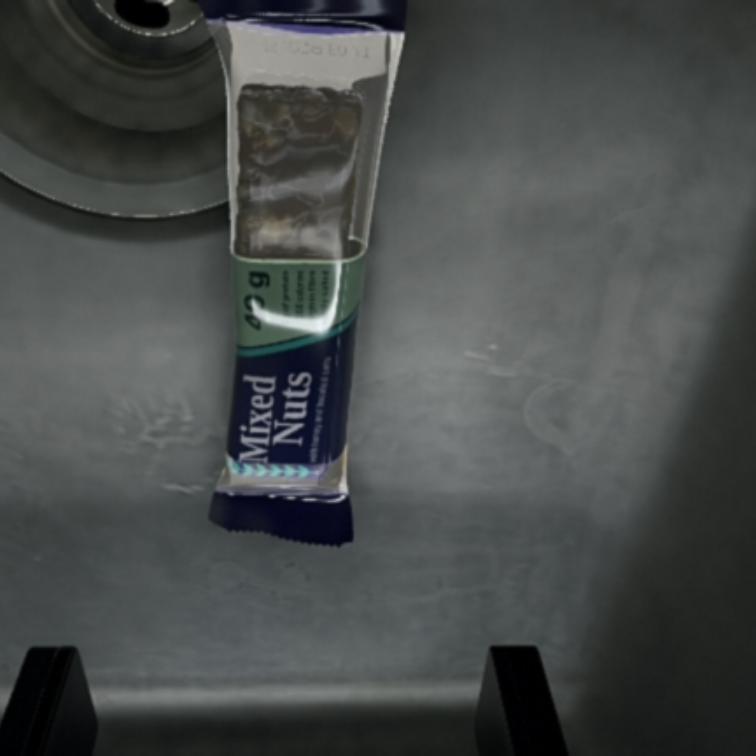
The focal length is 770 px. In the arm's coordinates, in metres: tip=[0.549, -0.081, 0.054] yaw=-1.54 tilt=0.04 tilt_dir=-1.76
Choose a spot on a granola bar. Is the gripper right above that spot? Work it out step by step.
Granola bar: at (321, 137)
Going straight down, the gripper lands at: (282, 352)
Error right in the picture ≈ 0.010 m
Error up in the picture ≈ 0.055 m
Picture right, in the arm's axes = (cos(yaw), sin(yaw)) = (cos(-1.54), sin(-1.54)) = (0.031, -1.000)
Picture up, in the arm's axes = (-sin(yaw), cos(yaw)) = (1.000, 0.031)
Move = error right * picture right + error up * picture up = 0.010 * (0.031, -1.000) + 0.055 * (1.000, 0.031) = (0.055, -0.008) m
Goal = tip + move = (0.549, -0.081) + (0.055, -0.008) = (0.604, -0.089) m
Length of the move = sqrt(0.055^2 + (-0.008)^2) = 0.056 m
Lined up (within 0.02 m)? 0.056 >= 0.02, so no
